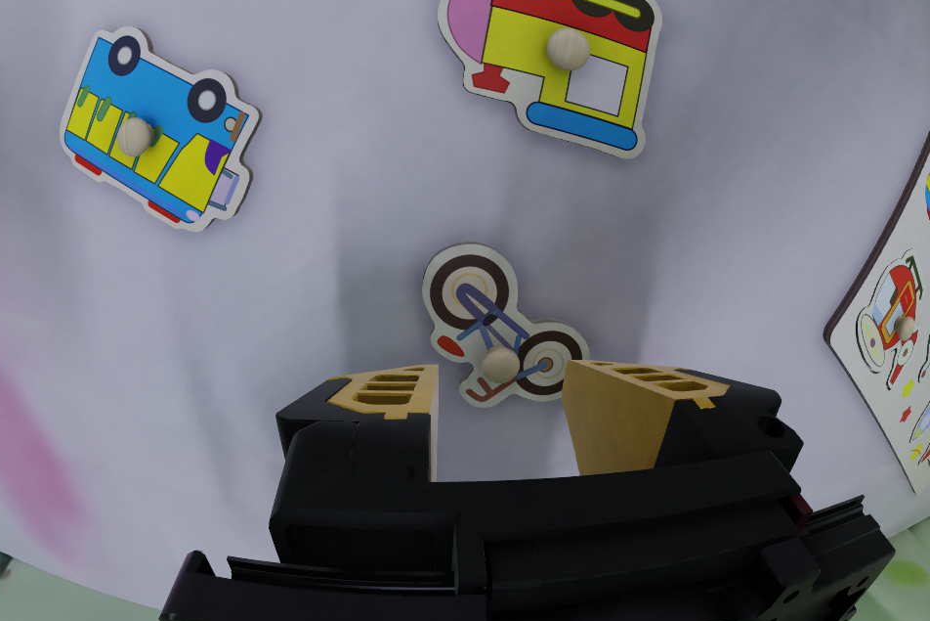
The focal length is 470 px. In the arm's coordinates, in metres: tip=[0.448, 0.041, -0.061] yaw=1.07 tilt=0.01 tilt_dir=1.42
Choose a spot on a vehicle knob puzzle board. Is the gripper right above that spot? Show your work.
Vehicle knob puzzle board: pixel (907, 394)
Going straight down, the gripper lands at: (499, 367)
Gap right in the image: about 0.266 m
Gap up in the image: about -0.041 m
Image right, in the arm's axes = (cos(yaw), sin(yaw)) = (cos(1.07), sin(1.07)) = (0.480, 0.877)
Image up, in the arm's axes = (-sin(yaw), cos(yaw)) = (-0.877, 0.480)
Move = gap right * image right + gap up * image up = 0.266 * (0.480, 0.877) + (-0.041) * (-0.877, 0.480) = (0.164, 0.214) m
Target = tip + move = (0.448, 0.041) + (0.164, 0.214) = (0.612, 0.255) m
Distance to move = sqrt(0.164^2 + 0.214^2) = 0.270 m
Lined up (within 0.02 m)? 0.270 >= 0.02, so no
